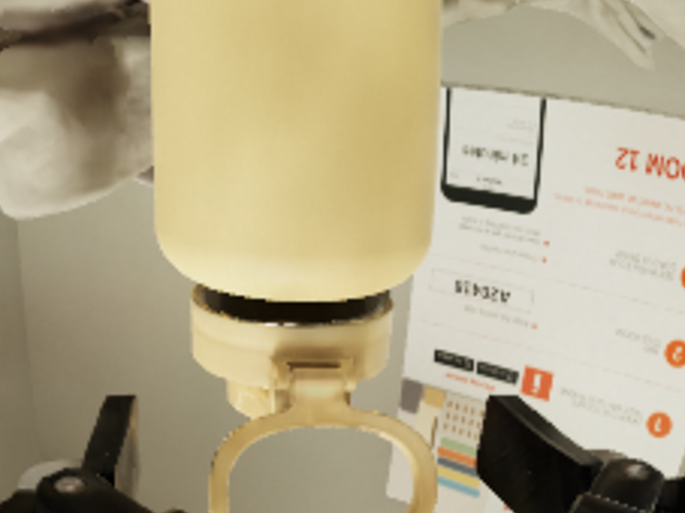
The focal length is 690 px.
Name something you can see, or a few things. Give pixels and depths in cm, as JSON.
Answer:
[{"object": "yellow water bottle", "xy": [336, 152], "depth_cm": 18.0}]

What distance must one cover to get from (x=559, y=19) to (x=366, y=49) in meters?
0.703

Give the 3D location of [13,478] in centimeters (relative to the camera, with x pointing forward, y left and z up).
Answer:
(145.6, 78.5, -52.5)

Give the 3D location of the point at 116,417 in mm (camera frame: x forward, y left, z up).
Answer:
(131, 46, -32)

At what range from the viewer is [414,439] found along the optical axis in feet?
0.631

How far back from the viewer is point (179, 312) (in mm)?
1186

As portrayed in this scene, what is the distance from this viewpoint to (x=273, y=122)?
0.577 ft

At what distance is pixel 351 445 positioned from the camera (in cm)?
104.5

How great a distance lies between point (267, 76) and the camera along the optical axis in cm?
17.3

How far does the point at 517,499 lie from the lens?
0.145m

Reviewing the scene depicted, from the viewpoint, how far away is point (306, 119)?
0.577ft

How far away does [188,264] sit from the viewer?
0.645 feet
